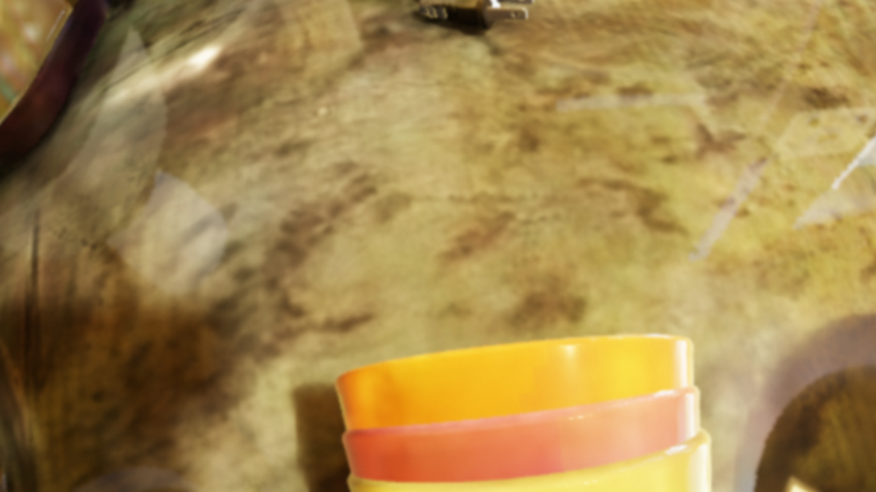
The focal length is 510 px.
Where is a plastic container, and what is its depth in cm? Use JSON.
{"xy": [567, 376], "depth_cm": 7.2}
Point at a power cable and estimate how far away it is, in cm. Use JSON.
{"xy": [467, 10], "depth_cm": 18.7}
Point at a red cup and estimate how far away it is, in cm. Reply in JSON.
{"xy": [499, 455], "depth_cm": 6.9}
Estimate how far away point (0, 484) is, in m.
0.130
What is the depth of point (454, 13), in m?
0.192
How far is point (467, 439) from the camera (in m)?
0.070
